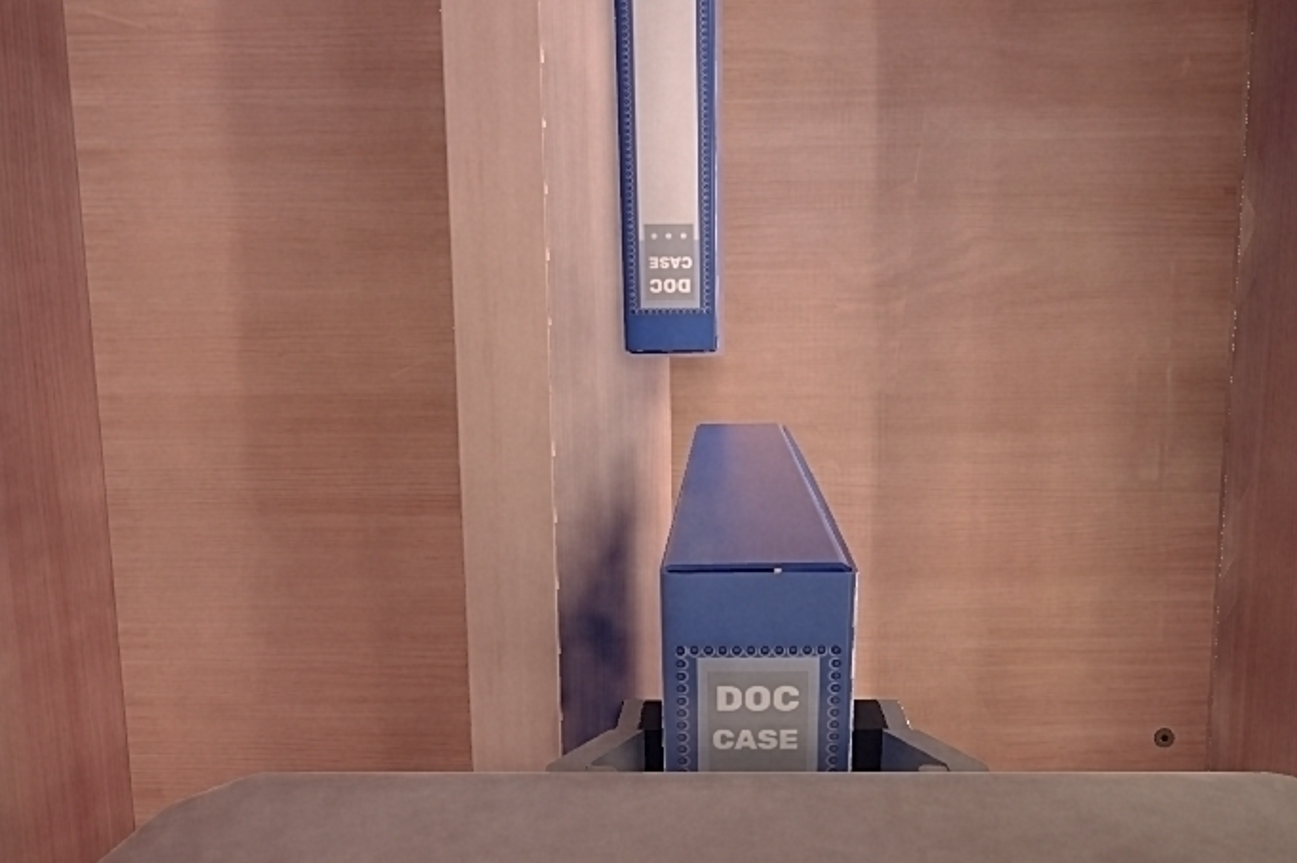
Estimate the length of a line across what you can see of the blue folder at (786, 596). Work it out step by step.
Actual size: about 3.8 cm
Opposite edges: (660, 596), (857, 596)
Size in the image = 857 - 660 = 197 px
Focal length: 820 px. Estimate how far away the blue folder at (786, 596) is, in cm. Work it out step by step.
Distance = focal length * actual size / size in the image = 820 * 3.8 / 197 = 15.8 cm
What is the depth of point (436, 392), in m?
0.574
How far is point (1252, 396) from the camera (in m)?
0.547
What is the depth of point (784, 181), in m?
0.557
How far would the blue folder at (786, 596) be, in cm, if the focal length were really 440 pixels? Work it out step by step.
Distance = focal length * actual size / size in the image = 440 * 3.8 / 197 = 8.5 cm
